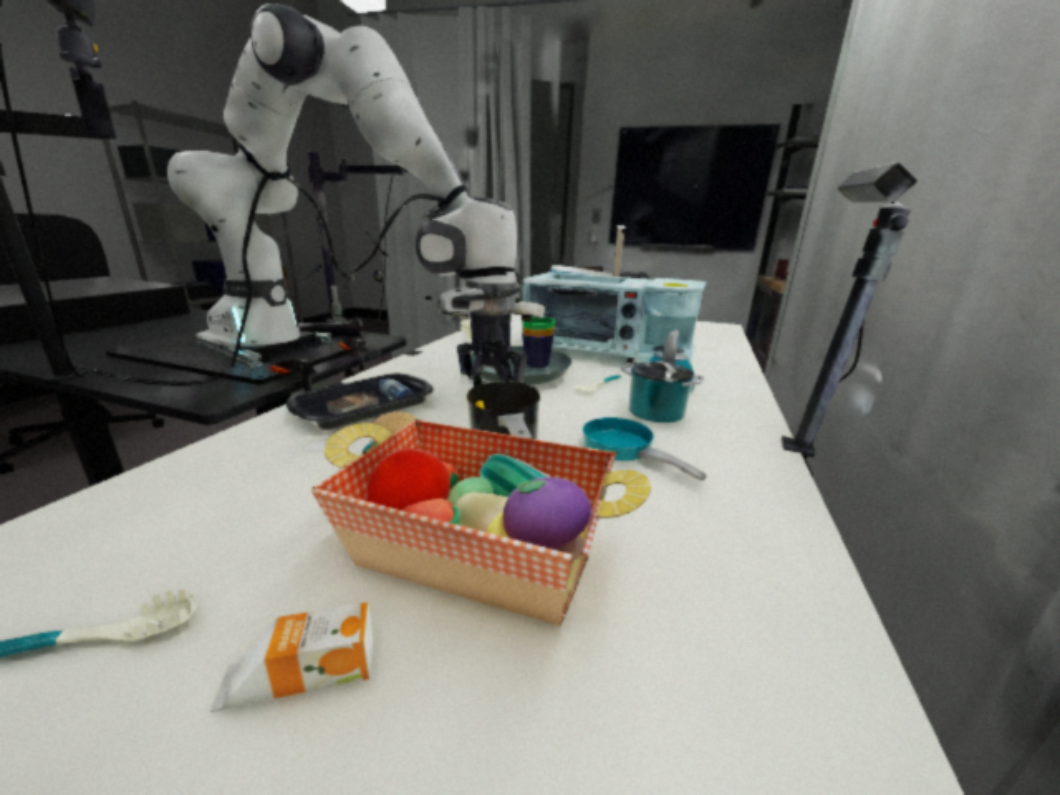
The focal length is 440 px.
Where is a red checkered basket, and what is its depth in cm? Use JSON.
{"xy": [370, 527], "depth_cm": 40.3}
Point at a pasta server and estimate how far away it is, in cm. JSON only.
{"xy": [181, 611], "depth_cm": 36.6}
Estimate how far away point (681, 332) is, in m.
1.141
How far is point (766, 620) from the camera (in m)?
0.400
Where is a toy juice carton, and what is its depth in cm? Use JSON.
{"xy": [302, 668], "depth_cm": 31.9}
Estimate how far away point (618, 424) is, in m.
0.761
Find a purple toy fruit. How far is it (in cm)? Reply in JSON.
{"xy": [540, 519], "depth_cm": 36.3}
